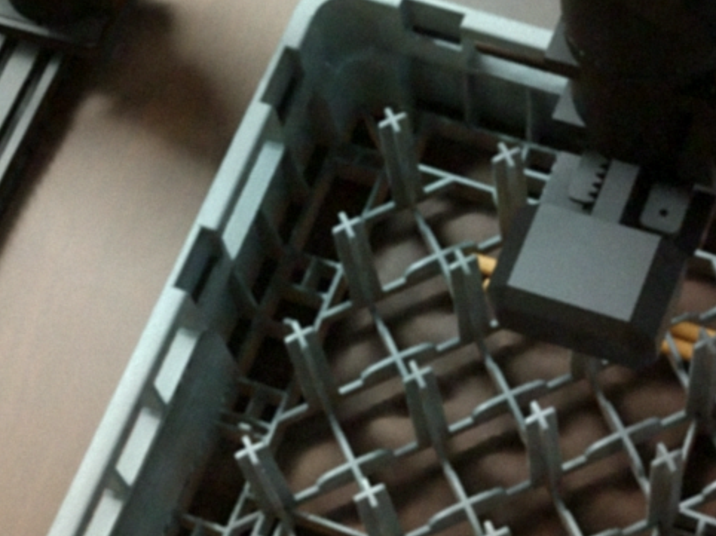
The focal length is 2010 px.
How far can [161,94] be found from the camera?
992mm

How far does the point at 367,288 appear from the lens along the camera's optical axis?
0.89 meters

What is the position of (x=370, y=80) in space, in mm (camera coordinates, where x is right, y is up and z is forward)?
(6, 88, 942)

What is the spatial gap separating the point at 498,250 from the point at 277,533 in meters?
0.17

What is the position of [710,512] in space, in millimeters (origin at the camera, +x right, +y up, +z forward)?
(154, -107, 873)

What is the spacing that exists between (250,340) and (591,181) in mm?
251

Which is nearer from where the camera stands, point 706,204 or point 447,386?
point 706,204

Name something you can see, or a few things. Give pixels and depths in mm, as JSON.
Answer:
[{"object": "grey dishwasher rack", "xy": [416, 46], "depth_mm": 906}]

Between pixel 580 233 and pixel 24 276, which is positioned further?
pixel 24 276

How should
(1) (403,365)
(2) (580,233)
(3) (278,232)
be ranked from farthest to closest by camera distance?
(3) (278,232) > (1) (403,365) > (2) (580,233)

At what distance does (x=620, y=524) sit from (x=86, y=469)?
0.774 ft

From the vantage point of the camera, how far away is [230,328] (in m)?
0.93

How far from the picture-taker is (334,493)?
89.7 cm

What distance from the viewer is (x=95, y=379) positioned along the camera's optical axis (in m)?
0.93

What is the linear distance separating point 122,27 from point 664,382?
316mm

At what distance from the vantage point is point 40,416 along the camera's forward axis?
92.9 centimetres

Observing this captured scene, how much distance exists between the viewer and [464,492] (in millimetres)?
861

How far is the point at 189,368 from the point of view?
0.86 metres
